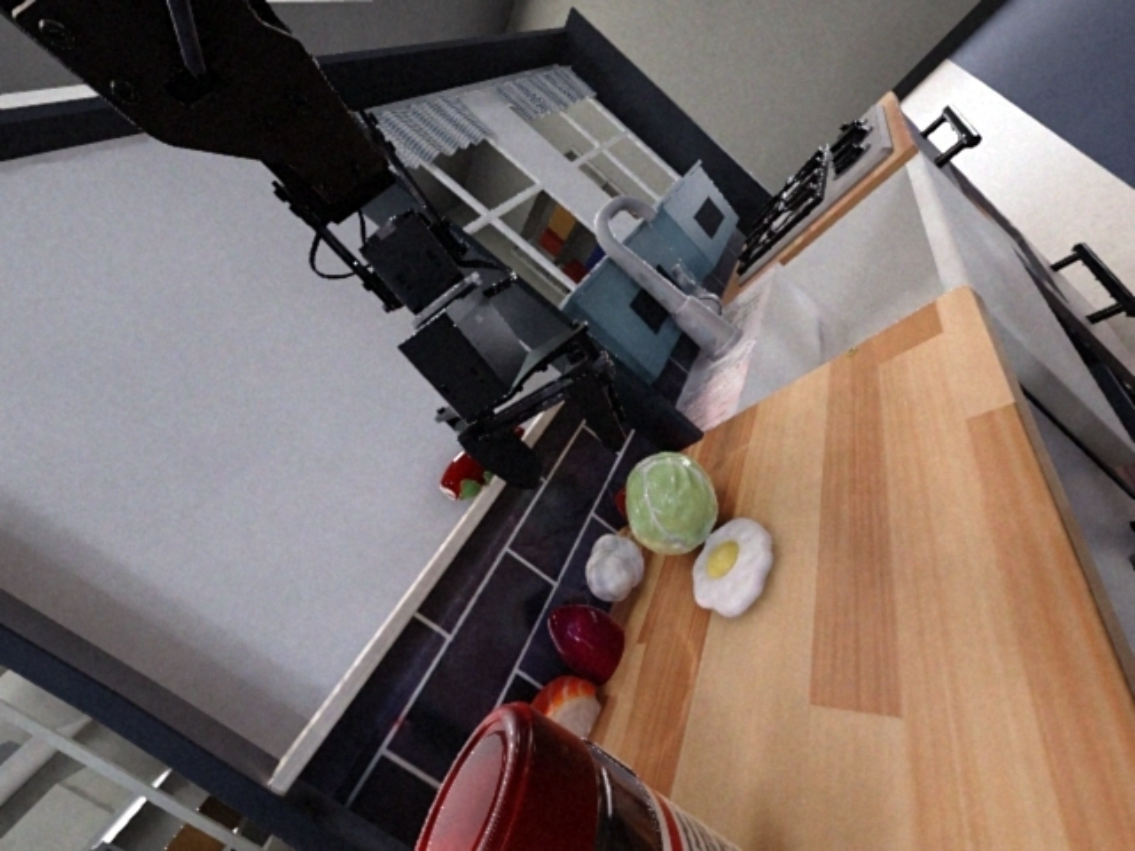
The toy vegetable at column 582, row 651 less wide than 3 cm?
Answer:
no
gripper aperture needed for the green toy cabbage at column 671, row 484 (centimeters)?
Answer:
5.5
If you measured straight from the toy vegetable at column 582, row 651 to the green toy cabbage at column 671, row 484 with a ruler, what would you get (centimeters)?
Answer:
11.7
